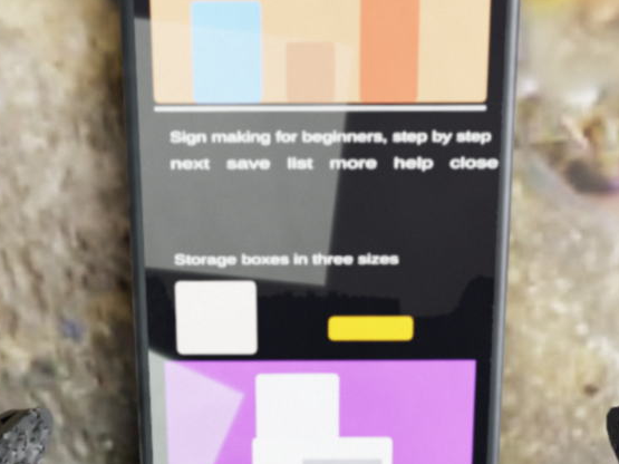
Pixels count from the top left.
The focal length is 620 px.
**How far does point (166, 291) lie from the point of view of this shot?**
It's roughly 135 mm from the lens.

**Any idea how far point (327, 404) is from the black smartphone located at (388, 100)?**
That's roughly 67 mm.

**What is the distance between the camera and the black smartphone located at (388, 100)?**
Close to 128 mm.

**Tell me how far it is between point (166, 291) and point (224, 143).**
Straight line: 34 mm.

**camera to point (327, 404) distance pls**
Its depth is about 140 mm.

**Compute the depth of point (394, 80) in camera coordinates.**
127 mm or so.

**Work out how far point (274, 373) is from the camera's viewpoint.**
The camera is 138 mm from point (274, 373).

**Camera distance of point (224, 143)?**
Maybe 129 mm.

